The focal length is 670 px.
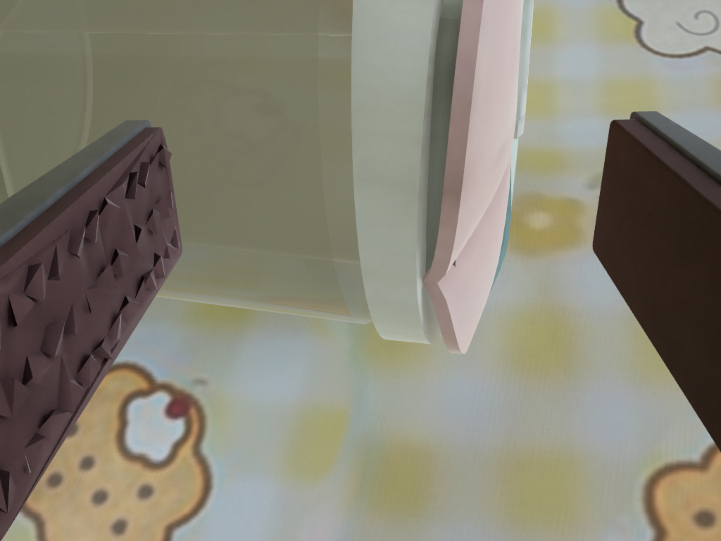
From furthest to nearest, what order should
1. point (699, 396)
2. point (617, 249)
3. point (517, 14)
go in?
point (517, 14)
point (617, 249)
point (699, 396)

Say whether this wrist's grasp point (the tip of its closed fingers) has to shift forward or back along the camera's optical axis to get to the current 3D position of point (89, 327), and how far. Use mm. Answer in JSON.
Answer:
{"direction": "back", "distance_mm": 26}

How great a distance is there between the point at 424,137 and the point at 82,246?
2.21 inches

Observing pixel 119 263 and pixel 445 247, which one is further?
pixel 445 247

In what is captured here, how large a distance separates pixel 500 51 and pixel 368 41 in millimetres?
21

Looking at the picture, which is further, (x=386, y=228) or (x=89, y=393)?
(x=386, y=228)

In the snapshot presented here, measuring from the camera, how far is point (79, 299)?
66 millimetres

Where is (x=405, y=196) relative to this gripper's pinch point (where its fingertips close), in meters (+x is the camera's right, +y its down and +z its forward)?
(0.003, 0.000, 0.012)

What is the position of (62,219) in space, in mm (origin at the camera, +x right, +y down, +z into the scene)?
(-28, -5, 64)

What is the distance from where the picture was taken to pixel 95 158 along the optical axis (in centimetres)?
7.7

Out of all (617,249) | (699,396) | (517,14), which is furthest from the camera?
(517,14)

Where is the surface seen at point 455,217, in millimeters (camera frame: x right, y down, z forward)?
(15, -8, 106)

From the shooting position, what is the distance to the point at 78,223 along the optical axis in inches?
2.63

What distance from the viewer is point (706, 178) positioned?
0.221ft

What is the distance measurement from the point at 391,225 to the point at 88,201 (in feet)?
0.176

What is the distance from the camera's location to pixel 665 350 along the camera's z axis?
0.071 meters

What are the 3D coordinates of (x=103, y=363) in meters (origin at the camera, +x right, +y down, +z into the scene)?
(-0.028, 0.010, 0.072)

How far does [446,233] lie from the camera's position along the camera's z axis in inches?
4.31

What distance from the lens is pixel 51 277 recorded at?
61 millimetres

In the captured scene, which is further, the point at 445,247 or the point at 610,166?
the point at 445,247

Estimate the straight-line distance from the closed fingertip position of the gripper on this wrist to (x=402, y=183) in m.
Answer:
0.012

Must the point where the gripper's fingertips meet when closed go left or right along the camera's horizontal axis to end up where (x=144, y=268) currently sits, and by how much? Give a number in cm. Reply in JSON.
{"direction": "left", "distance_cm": 3.1}

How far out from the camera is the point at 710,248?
0.061m

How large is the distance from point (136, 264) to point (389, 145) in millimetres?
43

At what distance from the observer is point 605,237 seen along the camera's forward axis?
0.091 metres

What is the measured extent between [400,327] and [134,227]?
0.069 m

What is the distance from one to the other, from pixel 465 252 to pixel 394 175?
30mm
